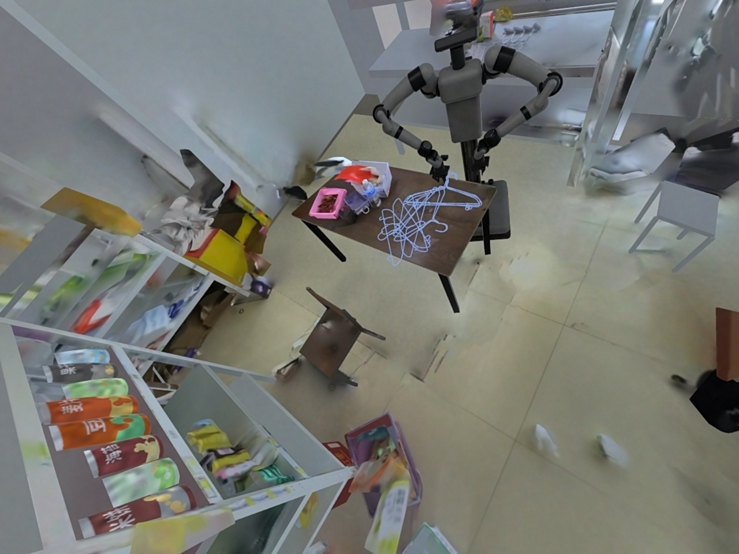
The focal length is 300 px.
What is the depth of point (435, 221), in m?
1.721
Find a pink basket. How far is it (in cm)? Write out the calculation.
Position in the image: (328, 201)
Endpoints: (322, 218), (336, 188)
Size in pixels = √((336 − 322)² + (218 − 188)²) = 33 px
Physical size ≈ 22.9 cm
Depth = focal length × physical size ÷ size in pixels = 300 × 22.9 ÷ 33 = 208.2 cm
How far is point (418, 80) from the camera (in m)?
1.377
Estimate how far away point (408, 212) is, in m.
1.827
